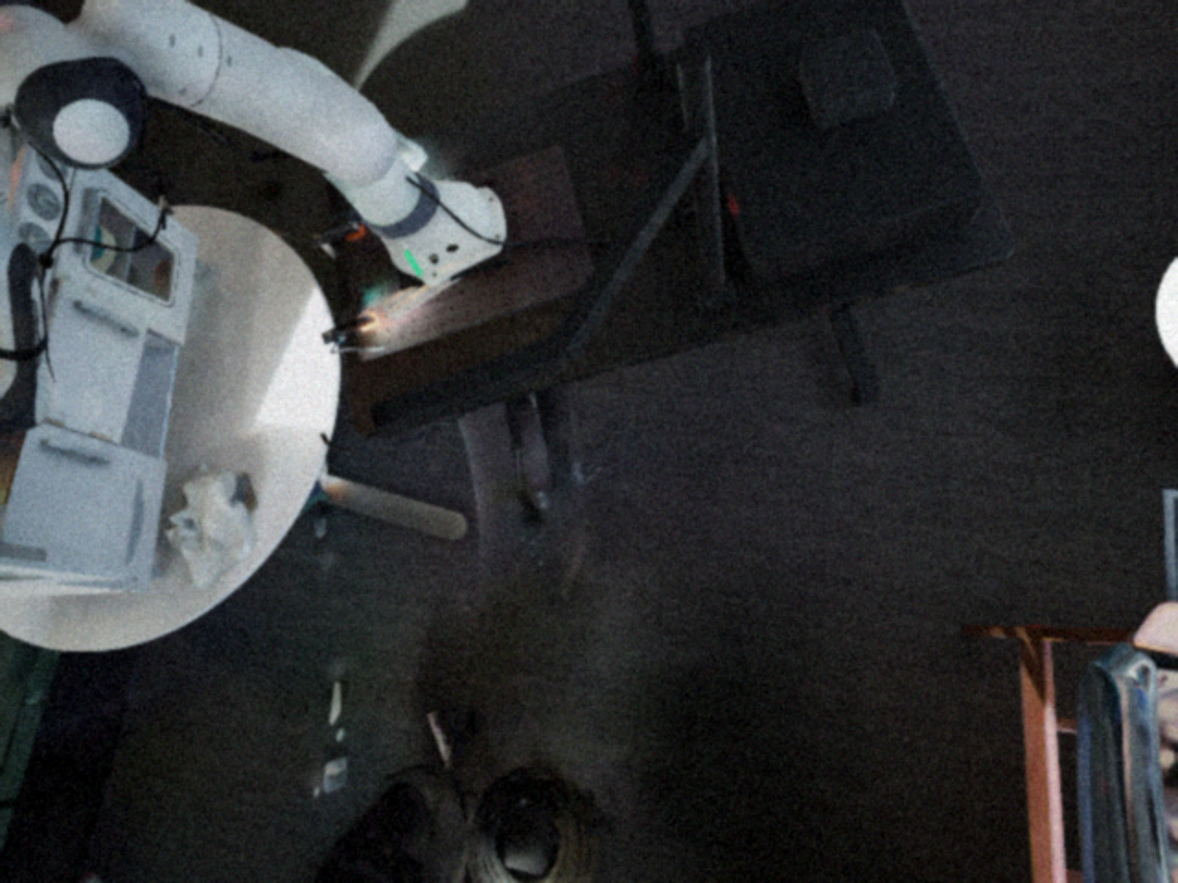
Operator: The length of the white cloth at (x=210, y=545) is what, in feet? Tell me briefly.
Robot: It measures roughly 0.8 ft.
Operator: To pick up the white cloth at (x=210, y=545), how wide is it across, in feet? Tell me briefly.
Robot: Probably around 0.5 ft.
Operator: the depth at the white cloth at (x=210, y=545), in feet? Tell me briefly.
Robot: Depth: 4.5 ft.
